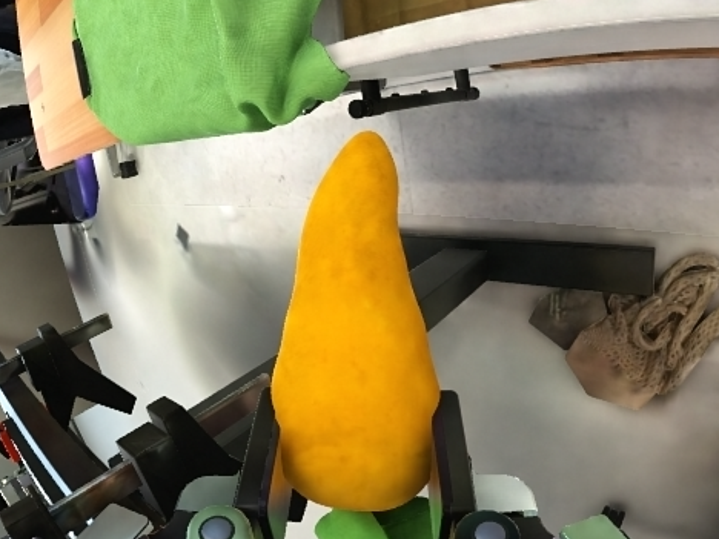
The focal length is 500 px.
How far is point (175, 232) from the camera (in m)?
1.434
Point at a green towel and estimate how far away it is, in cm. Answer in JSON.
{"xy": [169, 63], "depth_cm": 24.4}
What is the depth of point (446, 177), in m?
0.831
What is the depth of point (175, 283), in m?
1.544
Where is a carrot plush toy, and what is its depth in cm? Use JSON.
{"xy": [369, 441], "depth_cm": 9.8}
